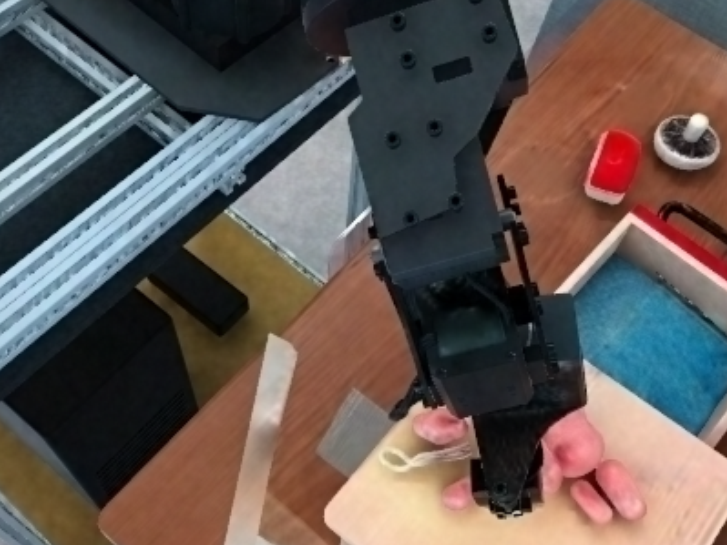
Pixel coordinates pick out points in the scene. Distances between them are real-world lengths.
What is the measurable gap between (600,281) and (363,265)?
16.1 centimetres

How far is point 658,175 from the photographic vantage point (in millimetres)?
649

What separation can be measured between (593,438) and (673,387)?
0.126 metres

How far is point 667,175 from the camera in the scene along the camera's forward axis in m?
0.650

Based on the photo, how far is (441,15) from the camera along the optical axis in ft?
0.816

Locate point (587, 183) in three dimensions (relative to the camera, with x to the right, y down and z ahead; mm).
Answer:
(163, -64, 622)

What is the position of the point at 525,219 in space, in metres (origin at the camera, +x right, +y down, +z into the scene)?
(0.118, -0.038, 0.621)

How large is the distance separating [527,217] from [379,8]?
0.386 m

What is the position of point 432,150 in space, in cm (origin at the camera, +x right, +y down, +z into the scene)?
(2.0, -3.5, 24.5)

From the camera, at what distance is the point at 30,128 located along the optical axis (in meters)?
0.649

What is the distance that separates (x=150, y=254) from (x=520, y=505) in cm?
35.6

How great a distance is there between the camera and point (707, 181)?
0.649 metres

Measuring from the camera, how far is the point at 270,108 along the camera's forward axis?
2.016 feet

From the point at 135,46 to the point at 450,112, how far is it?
0.453 metres

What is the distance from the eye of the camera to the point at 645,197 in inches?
25.11

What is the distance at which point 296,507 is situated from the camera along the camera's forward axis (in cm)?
50.4

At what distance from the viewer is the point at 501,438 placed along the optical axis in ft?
1.088
